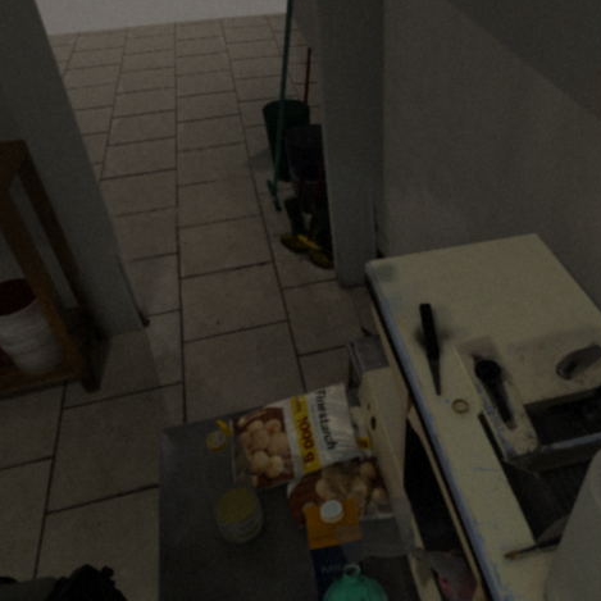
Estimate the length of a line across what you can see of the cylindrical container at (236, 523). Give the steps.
Real size ≈ 7.4 cm
Edges: (205, 487), (252, 476)
Size in the image = √((252 - 205)² + (487 - 476)²) = 48 px
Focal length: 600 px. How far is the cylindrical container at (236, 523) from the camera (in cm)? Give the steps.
Distance from the camera = focal length · real size / size in the image = 600 · 7.4 / 48 = 92.5 cm
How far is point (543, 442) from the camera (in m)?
0.809
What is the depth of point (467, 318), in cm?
93.7
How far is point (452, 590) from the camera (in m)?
0.869
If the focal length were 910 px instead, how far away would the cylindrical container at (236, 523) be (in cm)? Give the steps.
Distance from the camera = focal length · real size / size in the image = 910 · 7.4 / 48 = 140.3 cm
